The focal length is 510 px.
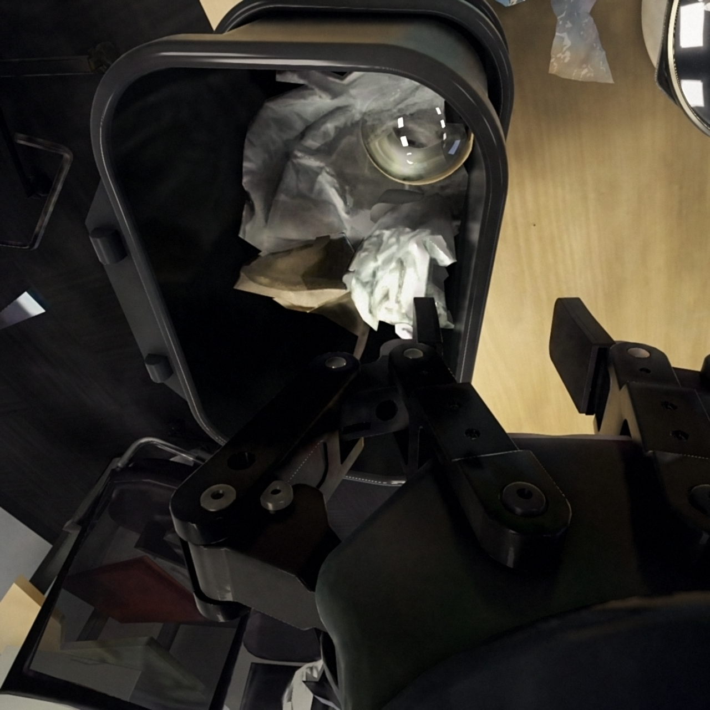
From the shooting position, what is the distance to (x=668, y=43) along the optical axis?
0.276 meters

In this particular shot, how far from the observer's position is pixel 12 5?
1.161m

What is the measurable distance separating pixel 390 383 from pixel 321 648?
0.059m

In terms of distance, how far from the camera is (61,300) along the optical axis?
1.786 m

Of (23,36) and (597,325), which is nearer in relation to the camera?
(597,325)

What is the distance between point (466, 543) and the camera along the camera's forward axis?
7.5 cm

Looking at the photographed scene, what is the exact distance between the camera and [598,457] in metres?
0.091

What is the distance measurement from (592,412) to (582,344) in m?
0.019

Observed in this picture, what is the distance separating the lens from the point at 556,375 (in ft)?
1.839

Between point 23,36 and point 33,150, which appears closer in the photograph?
point 23,36

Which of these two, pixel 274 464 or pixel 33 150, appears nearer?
pixel 274 464

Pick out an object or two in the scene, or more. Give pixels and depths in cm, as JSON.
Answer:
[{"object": "white crumpled paper", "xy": [411, 249], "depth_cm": 20.1}]

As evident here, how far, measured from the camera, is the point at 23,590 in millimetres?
1523

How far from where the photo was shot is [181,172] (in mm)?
199

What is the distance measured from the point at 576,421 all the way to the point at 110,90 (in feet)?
1.924

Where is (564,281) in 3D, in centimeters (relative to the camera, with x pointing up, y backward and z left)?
(7.0, -48.3, -20.0)

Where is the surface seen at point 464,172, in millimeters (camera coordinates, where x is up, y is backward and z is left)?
(93, -257, -56)

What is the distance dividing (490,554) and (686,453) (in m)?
0.038
